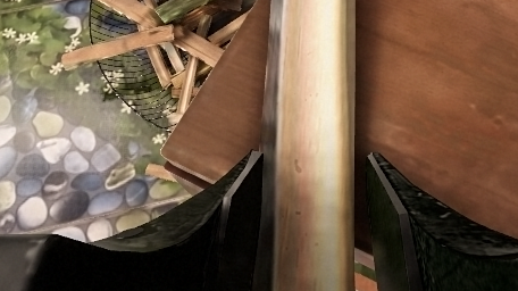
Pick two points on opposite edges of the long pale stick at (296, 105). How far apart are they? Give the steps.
Actual size ≈ 4.0 cm
Edges: (262, 105), (354, 105)
Size in the image = 354 - 262 = 92 px
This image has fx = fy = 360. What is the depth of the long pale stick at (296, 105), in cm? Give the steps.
Distance = focal length · actual size / size in the image = 360 · 4.0 / 92 = 15.7 cm
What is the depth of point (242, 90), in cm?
16.8
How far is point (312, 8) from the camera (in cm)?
17.3
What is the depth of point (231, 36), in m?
0.56
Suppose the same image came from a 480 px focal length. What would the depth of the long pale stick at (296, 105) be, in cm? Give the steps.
Distance = focal length · actual size / size in the image = 480 · 4.0 / 92 = 20.9 cm
